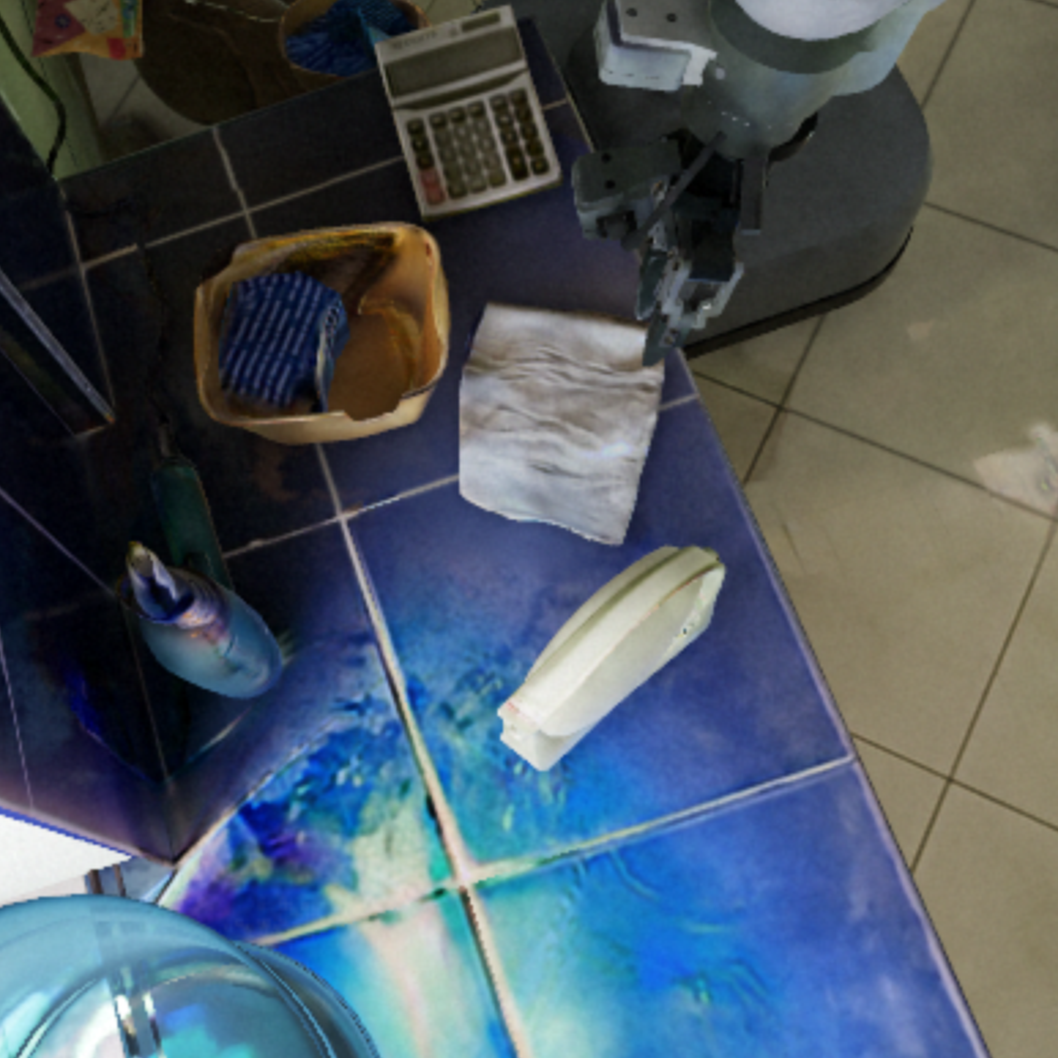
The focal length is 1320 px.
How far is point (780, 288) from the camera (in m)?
1.800
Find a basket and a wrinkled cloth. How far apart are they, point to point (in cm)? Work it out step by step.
Basket: at (362, 269), depth ≈ 106.7 cm
Wrinkled cloth: at (559, 403), depth ≈ 105.0 cm
Gap in the image plane ≈ 19.2 cm
Depth gap = 106.7 - 105.0 = 1.7 cm
Straight-line distance = sqrt(gap in the image plane^2 + depth gap^2) = sqrt(19.2^2 + 1.7^2) = 19.3 cm
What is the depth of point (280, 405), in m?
1.009
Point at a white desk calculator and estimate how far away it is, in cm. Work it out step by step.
Position in the image: (471, 105)
Edge pixels: (399, 133), (535, 94)
Apparent size = sqrt((535 - 399)^2 + (133 - 94)^2) = 141 px
Physical size ≈ 12.1 cm
Distance from the camera = focal length * physical size / apparent size = 1320 * 12.1 / 141 = 113.3 cm
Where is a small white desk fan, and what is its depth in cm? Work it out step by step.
Position in the image: (600, 665)
Edge pixels: (505, 740), (715, 552)
Apparent size = sqrt((715 - 505)^2 + (740 - 552)^2) = 282 px
Physical size ≈ 17.8 cm
Distance from the camera = focal length * physical size / apparent size = 1320 * 17.8 / 282 = 83.3 cm
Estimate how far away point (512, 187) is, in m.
1.113
